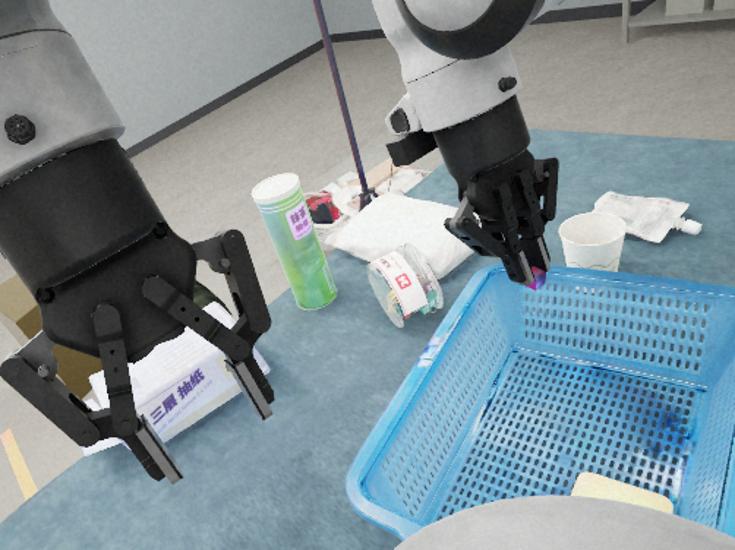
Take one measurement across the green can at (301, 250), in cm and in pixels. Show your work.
Real size: about 6.4 cm
Opposite edges: (279, 259), (320, 244)
Size in pixels = sqrt((320 - 279)^2 + (259 - 244)^2) = 44 px
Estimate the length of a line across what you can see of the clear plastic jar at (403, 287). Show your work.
Real size: about 8.3 cm
Opposite edges: (384, 256), (417, 310)
Size in pixels = sqrt((417 - 384)^2 + (310 - 256)^2) = 63 px
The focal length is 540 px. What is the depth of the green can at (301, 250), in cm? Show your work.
Depth = focal length * real size / size in pixels = 540 * 6.4 / 44 = 78.5 cm
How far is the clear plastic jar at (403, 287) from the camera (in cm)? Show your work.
Depth = focal length * real size / size in pixels = 540 * 8.3 / 63 = 71.1 cm
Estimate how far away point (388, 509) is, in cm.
42.4
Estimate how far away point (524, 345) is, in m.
0.63
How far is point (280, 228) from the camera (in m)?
0.74
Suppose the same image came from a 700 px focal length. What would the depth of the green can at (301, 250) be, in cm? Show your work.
Depth = focal length * real size / size in pixels = 700 * 6.4 / 44 = 101.8 cm
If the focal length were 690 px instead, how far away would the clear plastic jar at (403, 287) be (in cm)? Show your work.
Depth = focal length * real size / size in pixels = 690 * 8.3 / 63 = 90.9 cm
